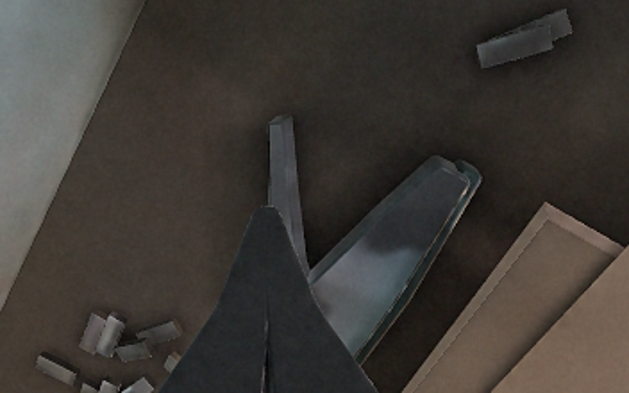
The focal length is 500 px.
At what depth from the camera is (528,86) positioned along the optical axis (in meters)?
0.208

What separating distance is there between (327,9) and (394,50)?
3.2cm

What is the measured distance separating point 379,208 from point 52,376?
0.209 meters

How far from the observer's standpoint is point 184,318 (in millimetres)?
260

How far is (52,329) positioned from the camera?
0.273 m

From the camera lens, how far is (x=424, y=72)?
21.0 centimetres

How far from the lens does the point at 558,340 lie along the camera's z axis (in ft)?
0.631

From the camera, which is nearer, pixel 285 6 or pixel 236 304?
pixel 236 304

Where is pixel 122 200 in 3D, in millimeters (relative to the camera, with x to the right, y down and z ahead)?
(-97, 2, 244)

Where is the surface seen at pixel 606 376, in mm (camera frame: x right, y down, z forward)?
(103, 64, 194)

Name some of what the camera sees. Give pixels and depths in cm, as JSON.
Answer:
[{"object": "blue-grey tapered bar", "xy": [361, 292], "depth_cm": 22.0}]

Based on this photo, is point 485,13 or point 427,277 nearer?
point 485,13

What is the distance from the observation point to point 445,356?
20.3 cm

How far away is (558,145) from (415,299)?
0.090 metres

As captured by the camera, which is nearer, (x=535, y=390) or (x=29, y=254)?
(x=535, y=390)

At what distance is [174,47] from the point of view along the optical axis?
0.218 metres

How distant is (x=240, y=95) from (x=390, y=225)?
0.087 m

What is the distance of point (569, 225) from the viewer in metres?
0.183
